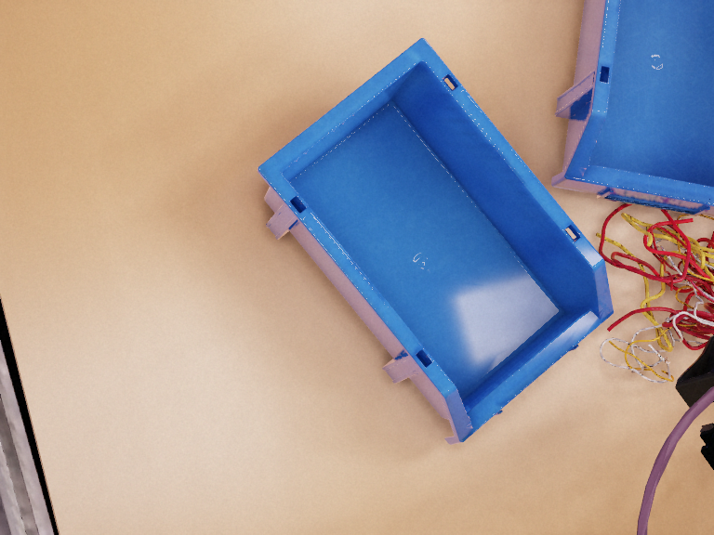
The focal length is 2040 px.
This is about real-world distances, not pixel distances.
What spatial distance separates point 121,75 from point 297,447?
0.303m

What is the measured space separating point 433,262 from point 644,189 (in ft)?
0.542

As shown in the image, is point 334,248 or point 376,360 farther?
point 376,360

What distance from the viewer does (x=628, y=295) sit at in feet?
5.107

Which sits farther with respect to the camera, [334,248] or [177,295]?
[177,295]

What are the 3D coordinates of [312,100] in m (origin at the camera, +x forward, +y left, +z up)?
(1.533, 0.033, 0.125)

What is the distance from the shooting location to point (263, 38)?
1533 mm

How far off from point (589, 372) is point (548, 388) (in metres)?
0.034

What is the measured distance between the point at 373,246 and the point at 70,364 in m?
0.240

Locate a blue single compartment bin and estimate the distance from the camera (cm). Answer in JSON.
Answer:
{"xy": [362, 194], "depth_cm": 152.6}

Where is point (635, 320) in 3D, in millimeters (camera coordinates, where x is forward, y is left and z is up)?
(1555, -212, -41)

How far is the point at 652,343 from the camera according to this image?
1555 millimetres

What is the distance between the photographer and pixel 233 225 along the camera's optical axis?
59.43 inches

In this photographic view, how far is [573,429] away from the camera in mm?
1534

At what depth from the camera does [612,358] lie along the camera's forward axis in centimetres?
154.7

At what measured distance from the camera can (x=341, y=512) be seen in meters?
1.495

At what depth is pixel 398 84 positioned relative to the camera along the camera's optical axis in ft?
4.826

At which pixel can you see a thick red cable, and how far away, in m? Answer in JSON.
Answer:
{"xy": [681, 233], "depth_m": 1.519}

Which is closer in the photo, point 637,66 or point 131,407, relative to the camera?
point 131,407
